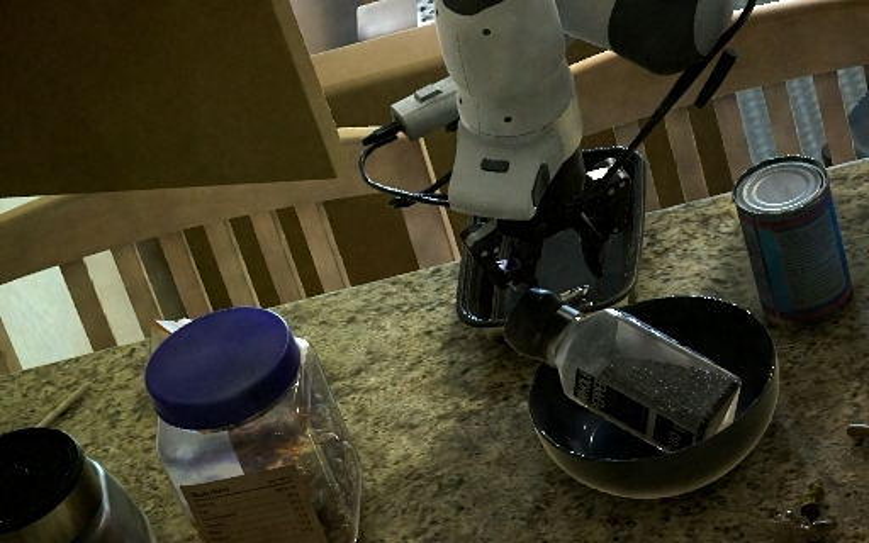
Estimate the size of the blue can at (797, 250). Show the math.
Real size ≈ 13.3 cm
Opposite edges: (773, 158), (817, 323)
Apparent size = √((817 - 773)² + (323 - 158)²) = 171 px
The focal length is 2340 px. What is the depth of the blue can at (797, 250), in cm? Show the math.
Depth = focal length · real size / apparent size = 2340 · 13.3 / 171 = 182.0 cm
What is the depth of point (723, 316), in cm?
176.4
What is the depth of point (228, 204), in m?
2.148
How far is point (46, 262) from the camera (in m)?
2.165
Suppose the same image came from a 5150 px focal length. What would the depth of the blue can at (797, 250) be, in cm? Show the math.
Depth = focal length · real size / apparent size = 5150 · 13.3 / 171 = 400.6 cm
